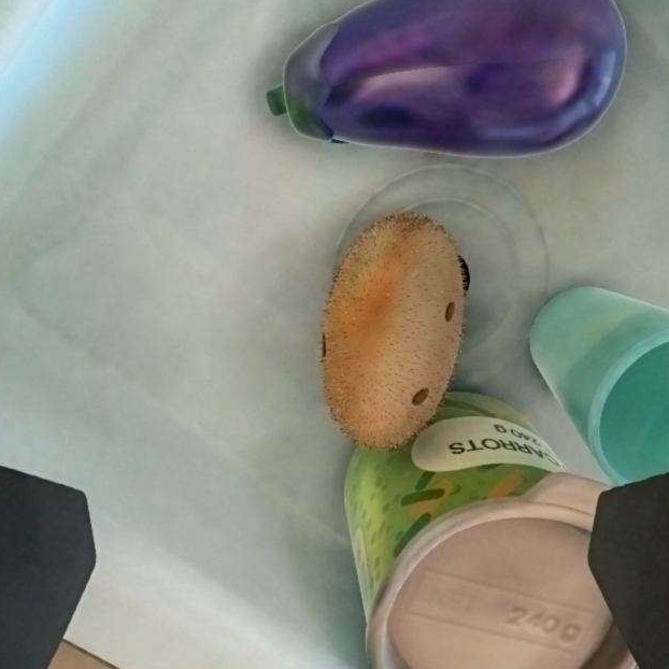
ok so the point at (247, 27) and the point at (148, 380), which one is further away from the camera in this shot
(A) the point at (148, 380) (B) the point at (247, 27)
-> (A)
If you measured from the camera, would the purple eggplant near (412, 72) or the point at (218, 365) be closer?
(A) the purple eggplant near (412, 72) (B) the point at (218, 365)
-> (A)
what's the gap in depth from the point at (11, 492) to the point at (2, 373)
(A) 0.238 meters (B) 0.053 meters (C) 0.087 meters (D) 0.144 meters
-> (C)
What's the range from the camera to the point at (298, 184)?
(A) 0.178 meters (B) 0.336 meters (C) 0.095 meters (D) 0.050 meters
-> (A)
